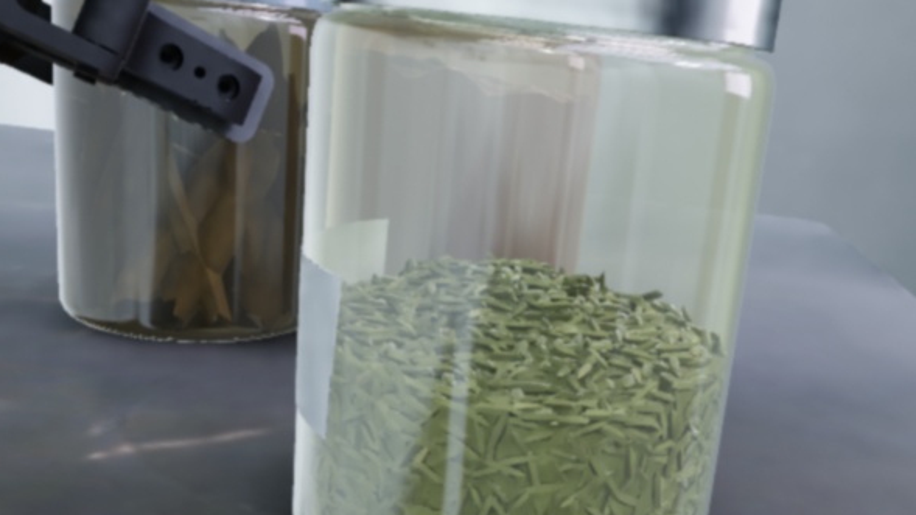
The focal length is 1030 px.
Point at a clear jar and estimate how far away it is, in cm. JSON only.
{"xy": [490, 164], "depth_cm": 14.7}
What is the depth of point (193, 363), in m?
0.286
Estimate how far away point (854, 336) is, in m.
0.404
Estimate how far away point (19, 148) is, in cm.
63.4
